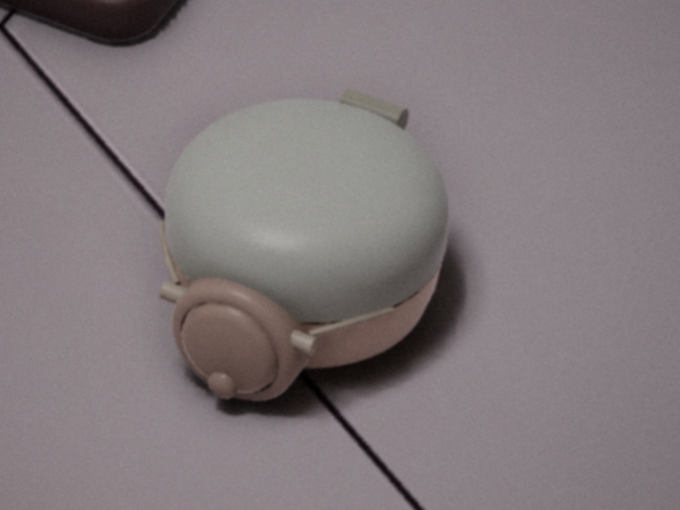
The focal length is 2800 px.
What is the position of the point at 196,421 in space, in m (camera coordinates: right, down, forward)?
(-0.030, 0.035, 0.584)

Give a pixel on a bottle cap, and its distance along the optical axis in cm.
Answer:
(261,207), 57.2 cm

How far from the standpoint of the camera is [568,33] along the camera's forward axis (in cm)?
66.4

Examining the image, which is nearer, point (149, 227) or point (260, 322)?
point (260, 322)

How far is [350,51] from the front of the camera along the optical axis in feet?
2.17

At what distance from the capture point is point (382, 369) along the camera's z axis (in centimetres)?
59.4

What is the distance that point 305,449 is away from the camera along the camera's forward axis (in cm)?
57.9

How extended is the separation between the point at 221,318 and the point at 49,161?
0.279ft

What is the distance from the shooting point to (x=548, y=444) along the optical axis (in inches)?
22.83

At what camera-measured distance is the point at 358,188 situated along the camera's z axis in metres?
0.58

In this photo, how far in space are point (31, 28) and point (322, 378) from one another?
0.426 feet

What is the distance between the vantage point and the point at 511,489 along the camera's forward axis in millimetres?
572

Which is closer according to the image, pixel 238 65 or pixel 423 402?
pixel 423 402

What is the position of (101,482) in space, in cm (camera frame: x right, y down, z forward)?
(-4.9, 4.7, 57.4)

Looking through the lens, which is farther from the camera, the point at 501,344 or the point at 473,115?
the point at 473,115

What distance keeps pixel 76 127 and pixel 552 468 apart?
5.70 inches

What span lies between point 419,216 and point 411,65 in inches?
3.44

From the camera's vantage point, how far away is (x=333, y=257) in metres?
0.57
